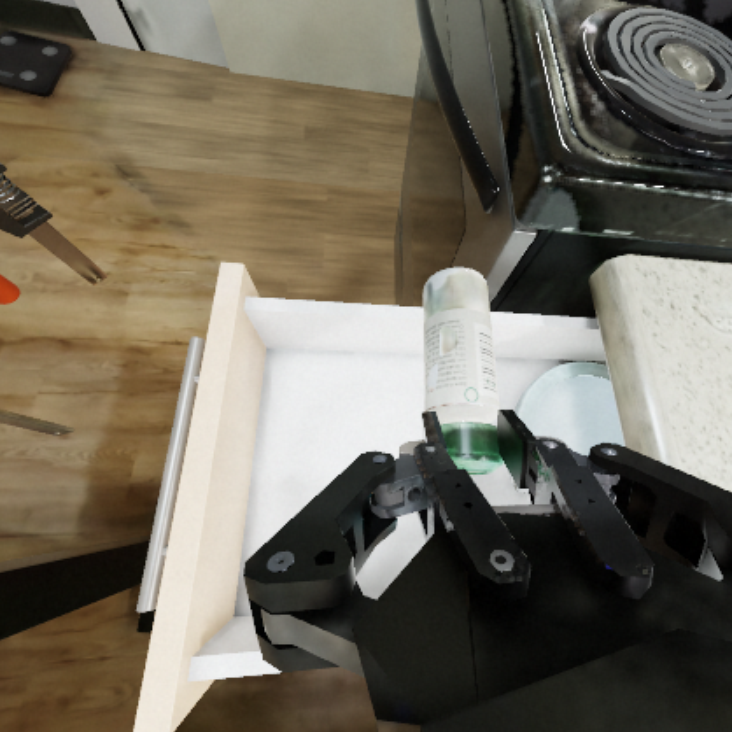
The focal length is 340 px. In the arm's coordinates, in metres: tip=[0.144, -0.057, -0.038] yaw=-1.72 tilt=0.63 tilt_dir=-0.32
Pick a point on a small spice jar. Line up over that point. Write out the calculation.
Small spice jar: pixel (466, 370)
Spot straight below the gripper: (452, 437)
Gap right in the image ≈ 0.001 m
Gap up in the image ≈ 0.028 m
Image right, in the arm's axes = (cos(yaw), sin(yaw)) = (cos(-1.72), sin(-1.72)) = (-0.149, -0.989)
Image up, in the arm's axes = (-sin(yaw), cos(yaw)) = (0.989, -0.149)
Move = gap right × image right + gap up × image up = 0.001 × (-0.149, -0.989) + 0.028 × (0.989, -0.149) = (0.028, -0.005) m
New position = tip + move = (0.144, -0.057) + (0.028, -0.005) = (0.172, -0.062) m
Length of the move = √(0.028² + (-0.005)²) = 0.028 m
Lined up before the move (within 0.02 m)? 0.028 ≥ 0.02, so no
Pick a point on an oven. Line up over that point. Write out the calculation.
Oven: pixel (480, 237)
Spot straight below the gripper: (452, 437)
Gap right in the image ≈ 0.063 m
Gap up in the image ≈ 0.210 m
Image right, in the arm's axes = (cos(yaw), sin(yaw)) = (cos(-1.72), sin(-1.72)) = (-0.149, -0.989)
Image up, in the arm's axes = (-sin(yaw), cos(yaw)) = (0.989, -0.149)
Move = gap right × image right + gap up × image up = 0.063 × (-0.149, -0.989) + 0.210 × (0.989, -0.149) = (0.198, -0.094) m
New position = tip + move = (0.144, -0.057) + (0.198, -0.094) = (0.342, -0.151) m
Length of the move = √(0.198² + (-0.094)²) = 0.219 m
Lined up before the move (within 0.02 m)? 0.219 ≥ 0.02, so no
